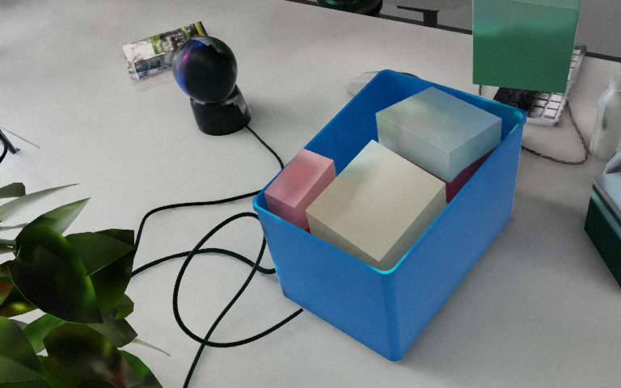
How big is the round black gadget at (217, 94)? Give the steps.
Real size ≈ 15.2 cm
Endpoints: (190, 38), (235, 132)
Apparent size = √((235 - 190)² + (132 - 38)²) = 104 px
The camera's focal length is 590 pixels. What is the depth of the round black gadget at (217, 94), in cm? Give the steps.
Depth = focal length × real size / apparent size = 590 × 15.2 / 104 = 86.2 cm
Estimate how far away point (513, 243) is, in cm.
66.5
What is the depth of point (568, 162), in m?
0.74
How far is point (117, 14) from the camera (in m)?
1.31
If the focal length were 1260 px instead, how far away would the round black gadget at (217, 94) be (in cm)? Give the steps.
Depth = focal length × real size / apparent size = 1260 × 15.2 / 104 = 184.2 cm
